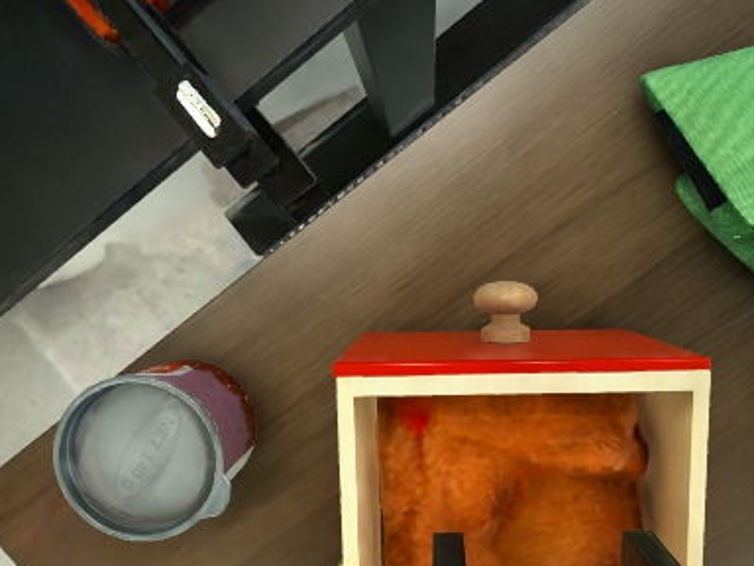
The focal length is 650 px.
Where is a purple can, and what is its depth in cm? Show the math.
Location: (209, 378)
Edge pixels: (170, 361), (251, 450)
Size in pixels = sqrt((251 - 170)^2 + (450 - 361)^2) = 120 px
Physical size: about 5.2 cm
Distance = focal length * physical size / size in pixels = 650 * 5.2 / 120 = 28.2 cm
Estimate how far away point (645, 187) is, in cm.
28.4
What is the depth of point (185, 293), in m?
1.01
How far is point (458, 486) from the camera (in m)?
0.23
